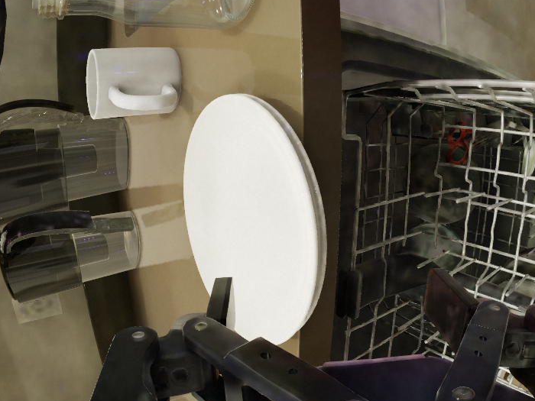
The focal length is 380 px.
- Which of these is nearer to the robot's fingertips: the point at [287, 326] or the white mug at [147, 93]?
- Considering the point at [287, 326] and the white mug, the one nearest the gripper tips turns out to be the point at [287, 326].
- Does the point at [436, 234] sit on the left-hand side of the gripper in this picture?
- No.
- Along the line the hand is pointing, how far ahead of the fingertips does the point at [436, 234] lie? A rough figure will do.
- The fingertips would draw even with the point at [436, 234] after a forward move of 33 centimetres.
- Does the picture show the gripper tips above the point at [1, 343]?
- Yes.
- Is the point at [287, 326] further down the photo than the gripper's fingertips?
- Yes.
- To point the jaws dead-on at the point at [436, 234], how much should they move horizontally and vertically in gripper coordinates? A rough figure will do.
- To center the point at [436, 234] on the tool axis, the gripper moves 23 centimetres right and 8 centimetres down.
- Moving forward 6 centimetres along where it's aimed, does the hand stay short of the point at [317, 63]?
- Yes.
